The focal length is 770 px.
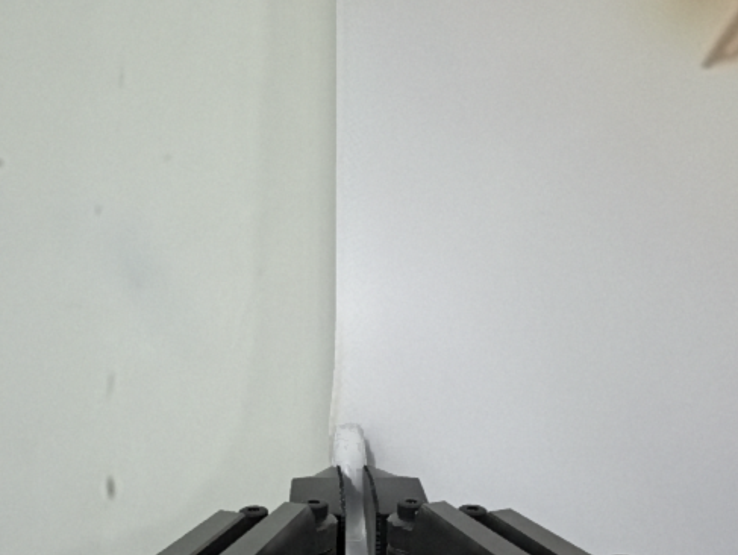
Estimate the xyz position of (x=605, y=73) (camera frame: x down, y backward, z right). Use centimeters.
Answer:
(-7.1, -28.4, 8.4)

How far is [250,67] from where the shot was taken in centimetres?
34.6

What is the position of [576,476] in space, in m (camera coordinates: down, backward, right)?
(0.061, -0.230, 0.063)

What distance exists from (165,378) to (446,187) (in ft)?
0.430

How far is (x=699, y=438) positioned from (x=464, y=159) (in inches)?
4.77

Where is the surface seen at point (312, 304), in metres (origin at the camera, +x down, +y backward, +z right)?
(0.011, -0.295, -0.022)

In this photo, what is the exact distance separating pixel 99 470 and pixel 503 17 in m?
0.232

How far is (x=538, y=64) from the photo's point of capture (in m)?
0.289

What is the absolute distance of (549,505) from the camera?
0.227m

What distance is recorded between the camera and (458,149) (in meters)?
0.279

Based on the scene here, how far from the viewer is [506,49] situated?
0.961 ft

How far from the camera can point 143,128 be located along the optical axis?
35.0cm

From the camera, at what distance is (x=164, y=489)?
281 mm

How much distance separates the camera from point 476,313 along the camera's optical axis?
0.833 feet

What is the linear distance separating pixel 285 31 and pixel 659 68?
15.8cm

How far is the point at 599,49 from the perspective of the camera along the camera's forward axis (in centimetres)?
28.8
